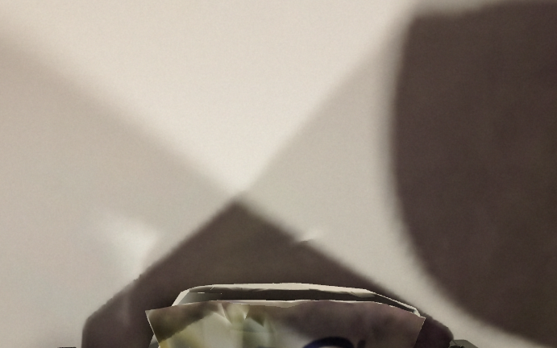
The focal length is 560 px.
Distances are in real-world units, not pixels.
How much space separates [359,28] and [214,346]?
2.19 inches

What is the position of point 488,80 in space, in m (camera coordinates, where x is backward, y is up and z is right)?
(-0.090, 0.014, 0.033)

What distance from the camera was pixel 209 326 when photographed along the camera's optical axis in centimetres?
8.9

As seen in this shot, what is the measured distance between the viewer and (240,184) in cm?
9.3

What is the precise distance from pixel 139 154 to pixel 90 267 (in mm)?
23

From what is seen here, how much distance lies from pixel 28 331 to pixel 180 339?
3.0 cm

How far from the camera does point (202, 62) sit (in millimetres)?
88

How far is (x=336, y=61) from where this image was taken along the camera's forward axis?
8.9 cm

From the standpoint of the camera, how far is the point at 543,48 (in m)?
0.09

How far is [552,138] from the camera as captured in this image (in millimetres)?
92

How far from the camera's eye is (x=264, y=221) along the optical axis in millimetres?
95

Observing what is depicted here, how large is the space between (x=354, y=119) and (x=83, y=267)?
5.4cm

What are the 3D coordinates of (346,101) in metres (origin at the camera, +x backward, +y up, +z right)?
(-0.090, 0.011, 0.011)

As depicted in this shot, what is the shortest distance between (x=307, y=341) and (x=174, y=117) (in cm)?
4.1

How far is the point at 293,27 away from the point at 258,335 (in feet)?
0.16

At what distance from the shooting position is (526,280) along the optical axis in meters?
0.10

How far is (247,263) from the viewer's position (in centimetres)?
9.7

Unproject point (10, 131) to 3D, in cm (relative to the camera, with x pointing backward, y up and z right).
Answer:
(-9.0, 0.7, -4.5)
